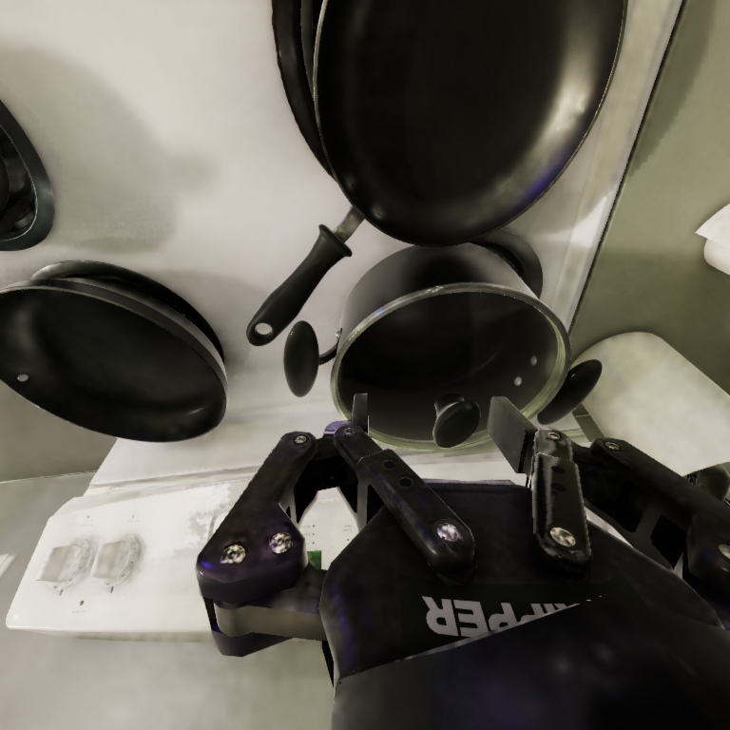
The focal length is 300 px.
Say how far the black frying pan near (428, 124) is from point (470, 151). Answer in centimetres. My estimate is 4.3 cm.
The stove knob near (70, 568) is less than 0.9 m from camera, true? yes
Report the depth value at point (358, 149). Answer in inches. Maybe 9.9 in.
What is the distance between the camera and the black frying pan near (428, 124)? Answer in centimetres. It's about 24.1 cm away.
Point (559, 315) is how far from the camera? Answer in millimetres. It's 382 mm away.
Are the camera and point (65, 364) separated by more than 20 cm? yes
